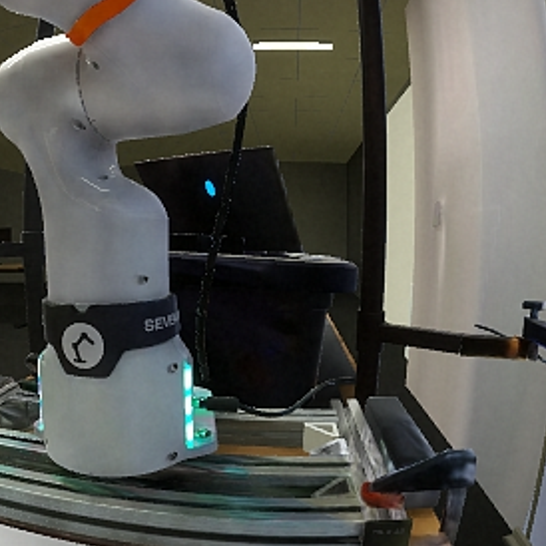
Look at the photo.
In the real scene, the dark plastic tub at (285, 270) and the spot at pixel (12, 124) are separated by 358 mm, point to point.
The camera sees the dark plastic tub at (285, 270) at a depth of 562 mm.
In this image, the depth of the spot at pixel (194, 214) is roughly 859 mm.
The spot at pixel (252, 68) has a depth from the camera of 331 mm.
